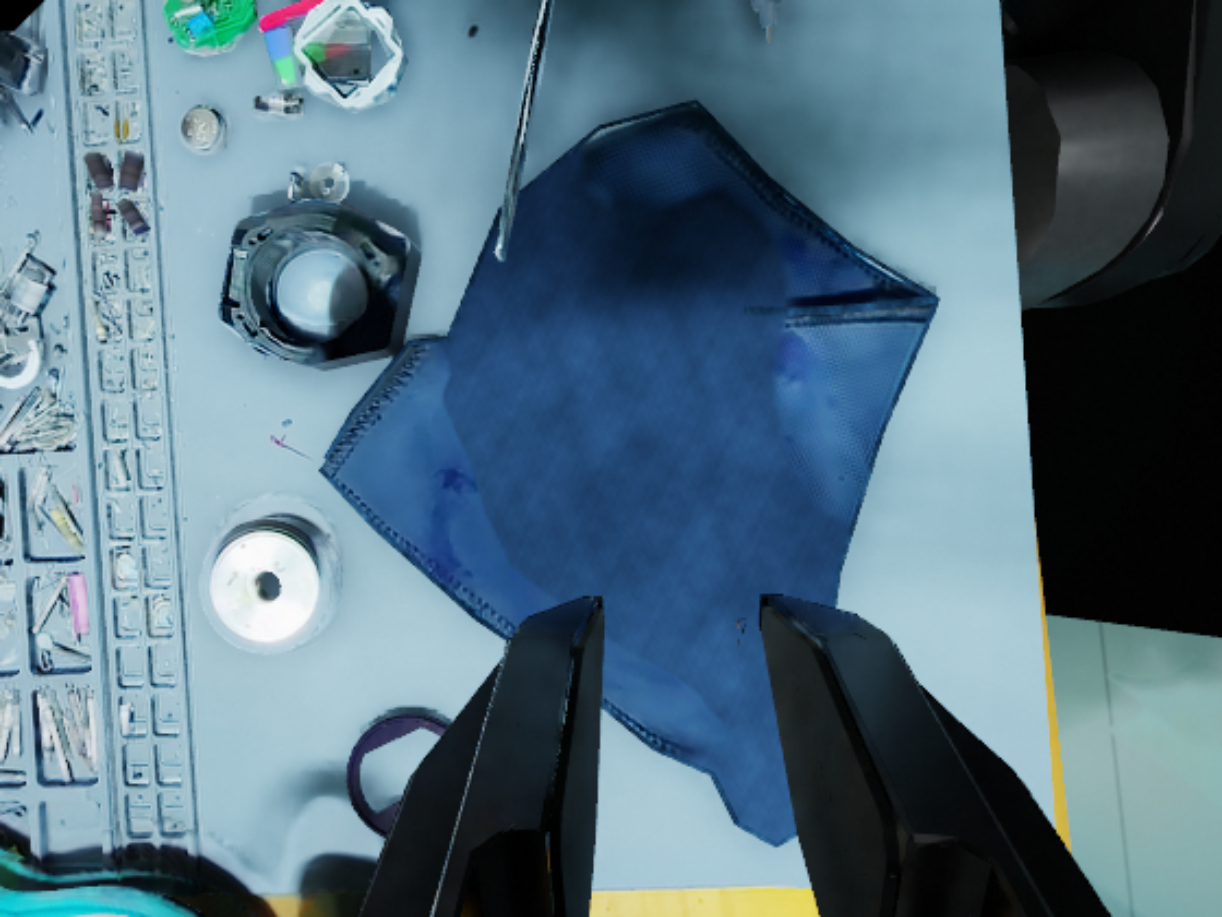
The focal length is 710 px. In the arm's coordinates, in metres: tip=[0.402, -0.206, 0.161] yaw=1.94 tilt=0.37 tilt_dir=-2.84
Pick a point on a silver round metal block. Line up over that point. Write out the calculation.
Silver round metal block: pixel (260, 623)
Spot straight below the gripper: (657, 549)
Gap right in the image ≈ -0.102 m
Gap up in the image ≈ -0.016 m
Image right, in the arm's axes = (cos(yaw), sin(yaw)) = (cos(1.94), sin(1.94)) = (-0.361, 0.933)
Image up, in the arm's axes = (-sin(yaw), cos(yaw)) = (-0.933, -0.361)
Move = gap right · image right + gap up · image up = -0.102 · (-0.361, 0.933) + (-0.016) · (-0.933, -0.361) = (0.052, -0.089) m
Goal = tip + move = (0.402, -0.206) + (0.052, -0.089) = (0.454, -0.295) m
Distance to move = √(0.052² + (-0.089)²) = 0.103 m
Lined up already (within 0.02 m)? 0.103 ≥ 0.02, so no
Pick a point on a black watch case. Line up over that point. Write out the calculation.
Black watch case: pixel (361, 278)
Spot straight below the gripper: (657, 549)
Gap right in the image ≈ -0.075 m
Gap up in the image ≈ 0.072 m
Image right, in the arm's axes = (cos(yaw), sin(yaw)) = (cos(1.94), sin(1.94)) = (-0.361, 0.933)
Image up, in the arm's axes = (-sin(yaw), cos(yaw)) = (-0.933, -0.361)
Move = gap right · image right + gap up · image up = -0.075 · (-0.361, 0.933) + 0.072 · (-0.933, -0.361) = (-0.040, -0.096) m
Goal = tip + move = (0.402, -0.206) + (-0.040, -0.096) = (0.362, -0.302) m
Distance to move = √((-0.040)² + (-0.096)²) = 0.104 m
Lined up already (within 0.02 m)? 0.104 ≥ 0.02, so no
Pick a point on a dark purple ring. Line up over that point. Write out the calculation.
Dark purple ring: pixel (354, 789)
Spot straight below the gripper: (657, 549)
Gap right in the image ≈ -0.082 m
Gap up in the image ≈ -0.063 m
Image right, in the arm's axes = (cos(yaw), sin(yaw)) = (cos(1.94), sin(1.94)) = (-0.361, 0.933)
Image up, in the arm's axes = (-sin(yaw), cos(yaw)) = (-0.933, -0.361)
Move = gap right · image right + gap up · image up = -0.082 · (-0.361, 0.933) + (-0.063) · (-0.933, -0.361) = (0.088, -0.054) m
Goal = tip + move = (0.402, -0.206) + (0.088, -0.054) = (0.490, -0.260) m
Distance to move = √(0.088² + (-0.054)²) = 0.103 m
Lined up already (within 0.02 m)? 0.103 ≥ 0.02, so no
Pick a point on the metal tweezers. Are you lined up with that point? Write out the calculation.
Metal tweezers: pixel (502, 241)
Spot straight below the gripper: (657, 549)
Gap right in the image ≈ -0.031 m
Gap up in the image ≈ 0.066 m
Image right, in the arm's axes = (cos(yaw), sin(yaw)) = (cos(1.94), sin(1.94)) = (-0.361, 0.933)
Image up, in the arm's axes = (-sin(yaw), cos(yaw)) = (-0.933, -0.361)
Move = gap right · image right + gap up · image up = -0.031 · (-0.361, 0.933) + 0.066 · (-0.933, -0.361) = (-0.050, -0.053) m
Goal = tip + move = (0.402, -0.206) + (-0.050, -0.053) = (0.352, -0.259) m
Distance to move = √((-0.050)² + (-0.053)²) = 0.073 m
Lined up (within 0.02 m)? 0.073 ≥ 0.02, so no
